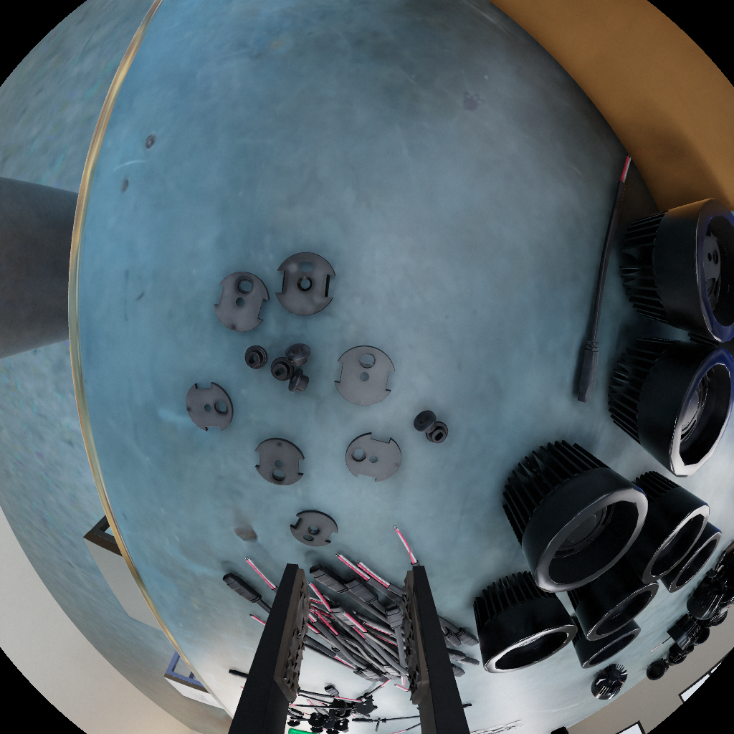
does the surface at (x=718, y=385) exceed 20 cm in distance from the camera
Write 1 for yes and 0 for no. 0
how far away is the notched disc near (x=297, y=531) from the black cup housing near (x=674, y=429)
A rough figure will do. The estimated distance from the notched disc near (x=297, y=531) to the black cup housing near (x=674, y=429) is 18 cm.
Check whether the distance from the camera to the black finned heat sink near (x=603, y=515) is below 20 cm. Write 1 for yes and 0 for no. 1
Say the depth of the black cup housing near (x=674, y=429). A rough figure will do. The z-distance from the camera to the black cup housing near (x=674, y=429) is 8 cm.
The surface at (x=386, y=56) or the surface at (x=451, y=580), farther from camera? Of the surface at (x=386, y=56) and the surface at (x=451, y=580), the one with the larger depth is the surface at (x=451, y=580).
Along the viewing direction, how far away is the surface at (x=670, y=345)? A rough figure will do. Looking through the camera, the surface at (x=670, y=345) is about 10 cm away.
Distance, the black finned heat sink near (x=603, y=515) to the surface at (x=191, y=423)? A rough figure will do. Measured point to point, the black finned heat sink near (x=603, y=515) and the surface at (x=191, y=423) are 20 cm apart.
